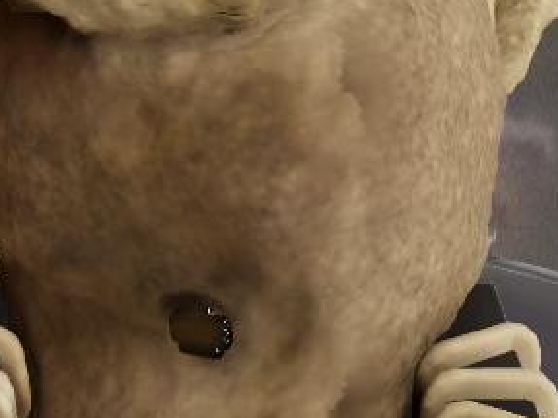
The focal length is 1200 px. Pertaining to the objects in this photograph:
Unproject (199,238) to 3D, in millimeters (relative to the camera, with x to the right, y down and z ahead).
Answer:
(-6, 2, 87)

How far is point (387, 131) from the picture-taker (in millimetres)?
87

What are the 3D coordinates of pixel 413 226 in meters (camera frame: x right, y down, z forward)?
(0.010, 0.001, 0.090)

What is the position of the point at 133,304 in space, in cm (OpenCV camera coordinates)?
(-1.1, 0.7, 9.3)

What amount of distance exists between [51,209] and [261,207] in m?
0.017

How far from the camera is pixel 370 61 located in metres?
0.087

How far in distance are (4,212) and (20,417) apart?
0.71 inches

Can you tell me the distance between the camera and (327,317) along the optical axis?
88 mm

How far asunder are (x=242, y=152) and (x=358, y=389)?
2.1cm

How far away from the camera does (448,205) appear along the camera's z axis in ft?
0.309

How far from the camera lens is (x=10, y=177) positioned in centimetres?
9.3

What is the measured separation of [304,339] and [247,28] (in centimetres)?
2.3

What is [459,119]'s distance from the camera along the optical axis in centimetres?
9.6

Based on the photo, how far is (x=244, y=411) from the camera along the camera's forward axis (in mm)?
89

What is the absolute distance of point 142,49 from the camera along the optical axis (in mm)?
86

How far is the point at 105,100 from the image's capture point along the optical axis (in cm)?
8.7
